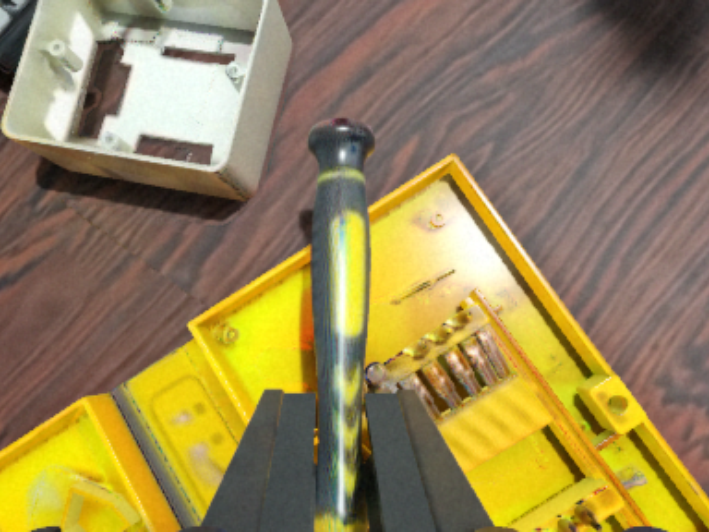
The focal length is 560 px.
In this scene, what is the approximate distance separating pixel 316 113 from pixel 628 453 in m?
0.154

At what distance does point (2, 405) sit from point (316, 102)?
0.525 ft

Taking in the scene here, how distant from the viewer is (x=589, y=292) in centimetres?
19.0

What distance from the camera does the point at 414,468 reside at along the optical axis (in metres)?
0.101

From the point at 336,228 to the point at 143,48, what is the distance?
0.428 feet

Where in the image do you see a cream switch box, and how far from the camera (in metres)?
(231, 111), 0.207 metres

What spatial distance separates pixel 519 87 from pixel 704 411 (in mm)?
121

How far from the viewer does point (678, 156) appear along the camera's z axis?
19.5 cm

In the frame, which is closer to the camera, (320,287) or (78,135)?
(320,287)

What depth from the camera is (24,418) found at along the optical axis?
20.0 cm

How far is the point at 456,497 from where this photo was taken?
0.091 meters

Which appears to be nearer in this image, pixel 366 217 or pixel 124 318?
pixel 366 217

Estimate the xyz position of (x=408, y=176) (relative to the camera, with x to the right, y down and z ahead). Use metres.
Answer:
(0.019, -0.032, 0.201)

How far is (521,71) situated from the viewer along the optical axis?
20.3 cm

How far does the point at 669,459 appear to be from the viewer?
0.551ft

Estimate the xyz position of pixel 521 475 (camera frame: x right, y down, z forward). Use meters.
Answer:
(0.053, 0.066, 0.182)

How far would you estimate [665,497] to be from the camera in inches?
7.00

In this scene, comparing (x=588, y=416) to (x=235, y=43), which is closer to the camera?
(x=588, y=416)
